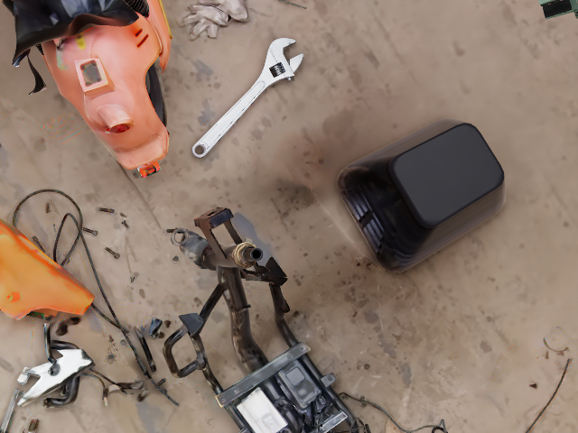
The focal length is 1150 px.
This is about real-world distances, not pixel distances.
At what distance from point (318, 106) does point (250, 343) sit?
1.945ft

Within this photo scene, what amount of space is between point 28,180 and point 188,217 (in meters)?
0.376

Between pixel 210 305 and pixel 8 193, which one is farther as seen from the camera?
pixel 8 193

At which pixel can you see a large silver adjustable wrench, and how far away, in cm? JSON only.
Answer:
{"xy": [277, 48], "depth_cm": 270.0}

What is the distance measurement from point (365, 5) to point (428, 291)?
27.69 inches

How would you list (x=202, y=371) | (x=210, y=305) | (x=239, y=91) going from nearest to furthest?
(x=210, y=305) < (x=202, y=371) < (x=239, y=91)

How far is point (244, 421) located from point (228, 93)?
0.765 meters

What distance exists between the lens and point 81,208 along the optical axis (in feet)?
8.619

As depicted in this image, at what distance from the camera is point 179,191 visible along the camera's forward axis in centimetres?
264.6

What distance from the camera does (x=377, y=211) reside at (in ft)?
8.371

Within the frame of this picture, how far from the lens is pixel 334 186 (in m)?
2.666

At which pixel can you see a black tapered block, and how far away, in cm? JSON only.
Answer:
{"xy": [413, 179], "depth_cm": 244.8}

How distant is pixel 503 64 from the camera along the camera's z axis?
108.03 inches

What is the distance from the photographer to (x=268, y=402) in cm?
249.0

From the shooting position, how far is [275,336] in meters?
2.592

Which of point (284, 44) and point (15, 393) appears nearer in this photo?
point (15, 393)

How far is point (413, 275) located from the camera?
103.69 inches

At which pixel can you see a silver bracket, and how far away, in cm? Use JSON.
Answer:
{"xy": [74, 366], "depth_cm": 251.7}

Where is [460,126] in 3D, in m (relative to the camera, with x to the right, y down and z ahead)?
(0.369, -0.194, 2.477)

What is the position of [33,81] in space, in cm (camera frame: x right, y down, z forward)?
(-59.5, -31.5, 268.1)
